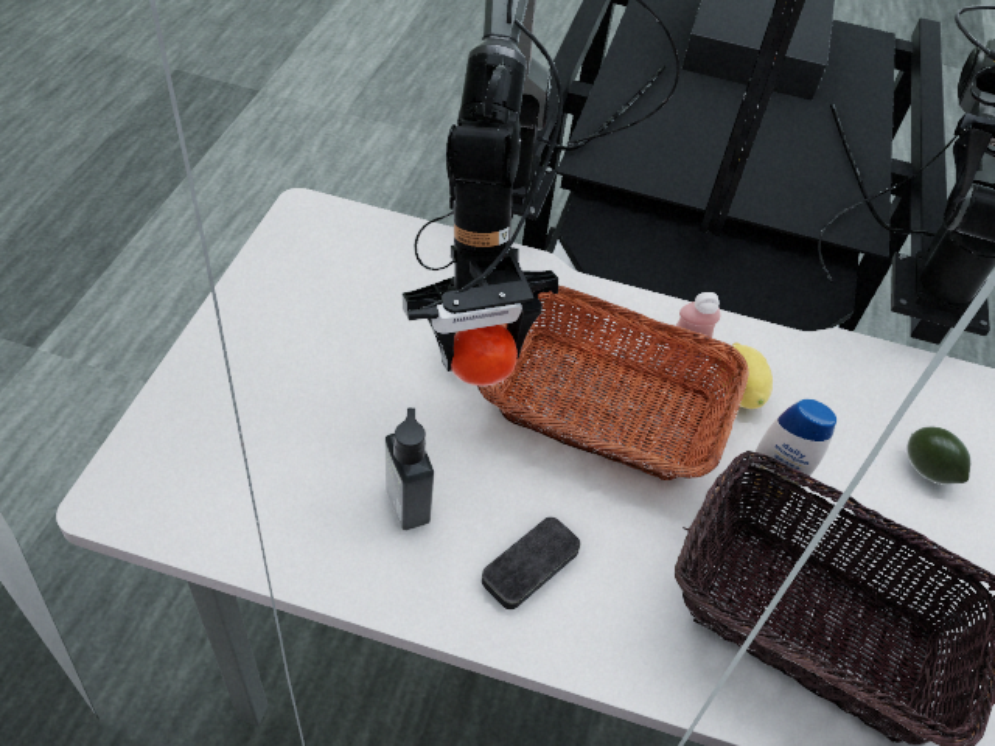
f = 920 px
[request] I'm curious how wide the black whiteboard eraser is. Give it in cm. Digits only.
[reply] 5.2
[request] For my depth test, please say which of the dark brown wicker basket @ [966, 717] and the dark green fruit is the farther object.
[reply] dark green fruit
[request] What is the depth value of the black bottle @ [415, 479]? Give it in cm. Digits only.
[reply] 91.7
